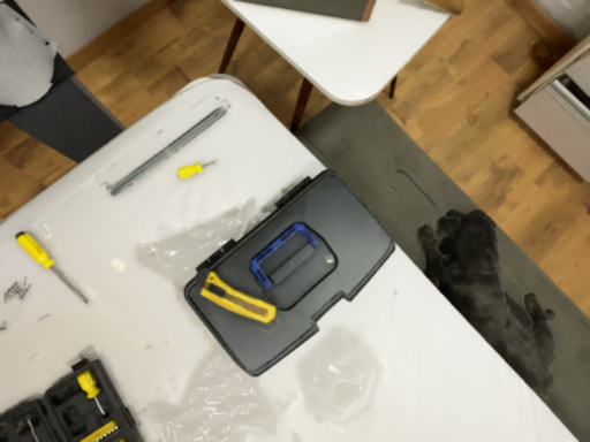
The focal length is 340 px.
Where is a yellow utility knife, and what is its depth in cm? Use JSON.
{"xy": [233, 304], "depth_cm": 54.4}
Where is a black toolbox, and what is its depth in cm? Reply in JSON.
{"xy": [295, 284], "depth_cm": 58.8}
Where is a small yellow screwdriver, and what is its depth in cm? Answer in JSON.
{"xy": [88, 386], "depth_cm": 62.3}
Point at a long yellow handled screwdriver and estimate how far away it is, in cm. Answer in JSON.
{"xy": [39, 253], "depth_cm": 67.1}
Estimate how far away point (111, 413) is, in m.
0.627
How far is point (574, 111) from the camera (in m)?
1.261
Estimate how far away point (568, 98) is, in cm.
125.4
